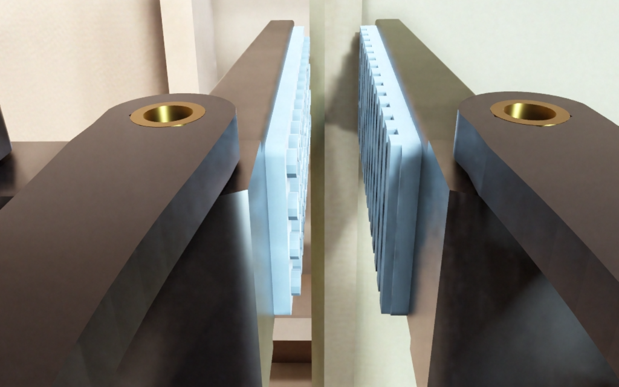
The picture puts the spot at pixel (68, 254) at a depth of 0.03 m.
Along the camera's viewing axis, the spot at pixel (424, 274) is 0.05 m out.
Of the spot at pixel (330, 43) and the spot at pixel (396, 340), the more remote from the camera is the spot at pixel (396, 340).
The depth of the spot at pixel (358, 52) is 0.11 m.
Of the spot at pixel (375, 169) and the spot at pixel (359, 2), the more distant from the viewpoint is the spot at pixel (359, 2).
